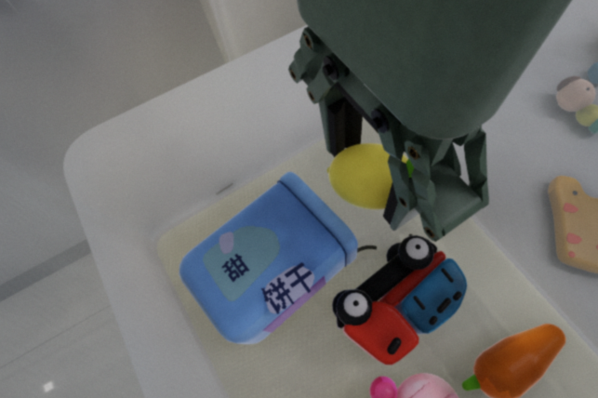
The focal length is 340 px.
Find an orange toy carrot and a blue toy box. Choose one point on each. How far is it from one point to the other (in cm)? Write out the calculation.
Orange toy carrot: pixel (507, 383), depth ≈ 20.2 cm
Blue toy box: pixel (312, 247), depth ≈ 20.9 cm
Gap in the image plane ≈ 14.3 cm
Depth gap = 20.9 - 20.2 = 0.7 cm
Total distance = √(gap in the image plane² + depth gap²) = √(14.3² + 0.7²) = 14.3 cm
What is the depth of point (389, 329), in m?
0.21
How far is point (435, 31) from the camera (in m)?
0.08
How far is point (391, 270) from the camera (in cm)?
22.7
